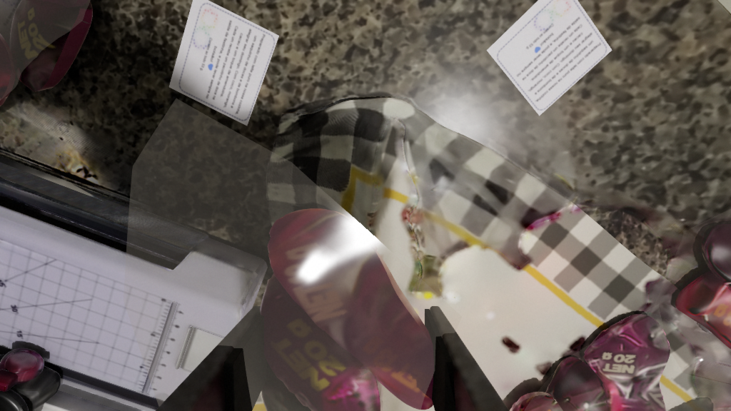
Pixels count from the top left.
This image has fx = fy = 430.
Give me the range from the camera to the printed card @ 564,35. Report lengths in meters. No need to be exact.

0.28 meters.

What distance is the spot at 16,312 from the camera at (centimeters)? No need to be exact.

27 centimeters.

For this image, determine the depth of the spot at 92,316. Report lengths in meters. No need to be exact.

0.27 meters.

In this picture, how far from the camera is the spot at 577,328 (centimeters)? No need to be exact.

34 centimeters.

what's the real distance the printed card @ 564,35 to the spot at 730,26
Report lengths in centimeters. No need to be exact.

11 centimeters.

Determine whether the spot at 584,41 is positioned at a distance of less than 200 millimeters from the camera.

No.

